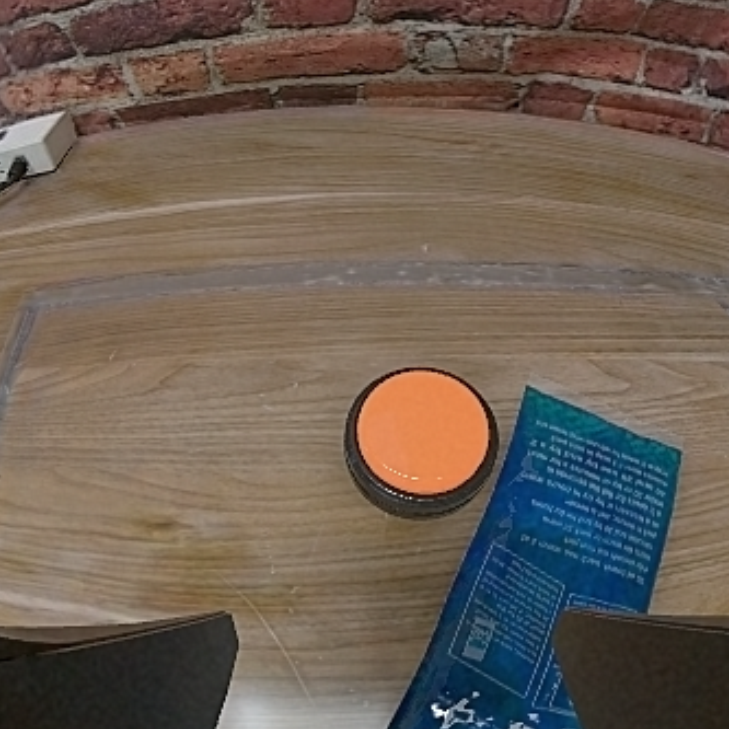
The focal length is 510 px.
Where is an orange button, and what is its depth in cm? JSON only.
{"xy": [403, 456], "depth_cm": 26.8}
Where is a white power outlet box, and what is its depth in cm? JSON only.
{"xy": [20, 156], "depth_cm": 42.7}
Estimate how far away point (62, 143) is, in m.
0.458
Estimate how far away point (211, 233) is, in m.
0.400
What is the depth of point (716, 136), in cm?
53.6
